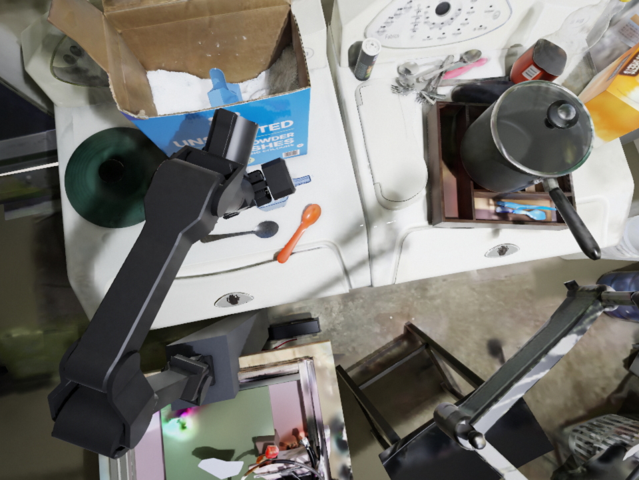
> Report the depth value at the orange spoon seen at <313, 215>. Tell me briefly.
Looking through the camera, the orange spoon seen at <313, 215> is about 670 millimetres away.
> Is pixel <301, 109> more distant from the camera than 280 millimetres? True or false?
True.
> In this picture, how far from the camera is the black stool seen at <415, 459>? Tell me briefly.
The black stool seen at <415, 459> sits 826 millimetres from the camera.
